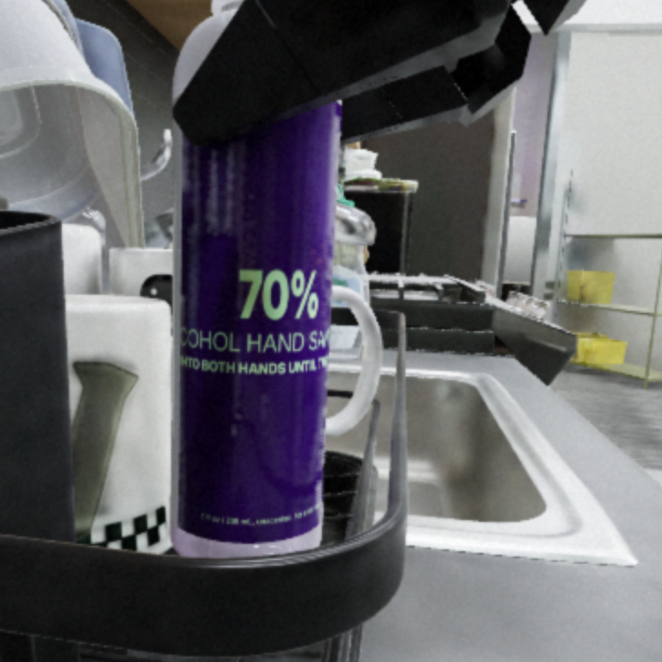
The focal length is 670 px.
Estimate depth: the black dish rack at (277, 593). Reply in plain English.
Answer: Looking through the camera, the black dish rack at (277, 593) is about 6.2 cm away.
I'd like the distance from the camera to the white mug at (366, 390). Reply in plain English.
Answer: The scene depth at the white mug at (366, 390) is 33.2 cm.
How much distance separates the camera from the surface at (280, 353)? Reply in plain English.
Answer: The surface at (280, 353) appears at a camera distance of 18.1 cm.
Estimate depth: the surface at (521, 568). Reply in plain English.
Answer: The surface at (521, 568) sits 34.4 cm from the camera.
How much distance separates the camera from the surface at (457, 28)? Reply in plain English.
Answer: Along the camera's viewing axis, the surface at (457, 28) is 14.0 cm out.
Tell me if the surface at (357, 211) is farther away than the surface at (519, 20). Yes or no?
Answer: Yes.
